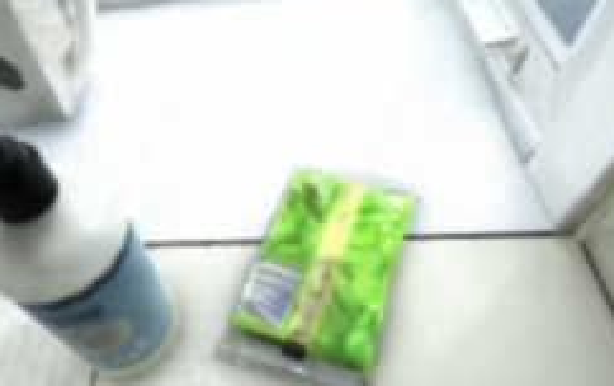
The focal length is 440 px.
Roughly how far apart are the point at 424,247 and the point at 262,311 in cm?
11.1

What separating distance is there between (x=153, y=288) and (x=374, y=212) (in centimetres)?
14.5

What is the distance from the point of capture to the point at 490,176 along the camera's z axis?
33.0cm

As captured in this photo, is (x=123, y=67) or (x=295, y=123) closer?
(x=295, y=123)

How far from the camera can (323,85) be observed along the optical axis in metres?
0.385

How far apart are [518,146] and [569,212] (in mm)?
64

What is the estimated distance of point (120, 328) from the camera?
0.187 meters

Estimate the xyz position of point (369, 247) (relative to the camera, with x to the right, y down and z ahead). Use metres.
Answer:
(0.031, 0.033, 0.273)

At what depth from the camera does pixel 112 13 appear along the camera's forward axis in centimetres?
45.8

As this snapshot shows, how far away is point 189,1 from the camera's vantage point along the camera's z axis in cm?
46.8

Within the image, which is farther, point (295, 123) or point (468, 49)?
point (468, 49)

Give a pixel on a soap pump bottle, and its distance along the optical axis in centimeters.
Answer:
[79, 237], 14.6 centimeters

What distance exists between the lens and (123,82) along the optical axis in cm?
38.9

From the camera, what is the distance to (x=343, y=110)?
36.7 cm

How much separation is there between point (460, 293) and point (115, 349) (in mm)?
195

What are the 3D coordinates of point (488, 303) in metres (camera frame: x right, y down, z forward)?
(0.094, 0.063, 0.275)

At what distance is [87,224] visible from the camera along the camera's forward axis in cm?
15.0

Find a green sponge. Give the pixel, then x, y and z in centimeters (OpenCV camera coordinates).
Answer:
[320, 222], at (0.3, 1.9, 28.2)
